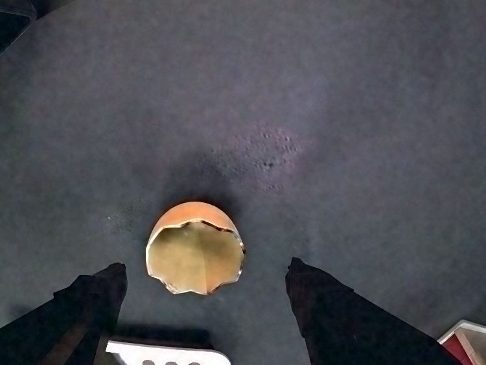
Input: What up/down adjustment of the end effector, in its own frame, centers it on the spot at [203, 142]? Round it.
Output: 4 cm up
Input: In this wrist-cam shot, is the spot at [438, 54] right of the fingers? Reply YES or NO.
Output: YES
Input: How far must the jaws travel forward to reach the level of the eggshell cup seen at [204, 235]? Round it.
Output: 4 cm
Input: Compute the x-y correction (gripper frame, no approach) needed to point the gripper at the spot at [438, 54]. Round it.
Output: 12 cm right and 8 cm up
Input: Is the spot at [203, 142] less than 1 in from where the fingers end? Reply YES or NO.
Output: NO
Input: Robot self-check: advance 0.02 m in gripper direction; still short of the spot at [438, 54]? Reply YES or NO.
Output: YES
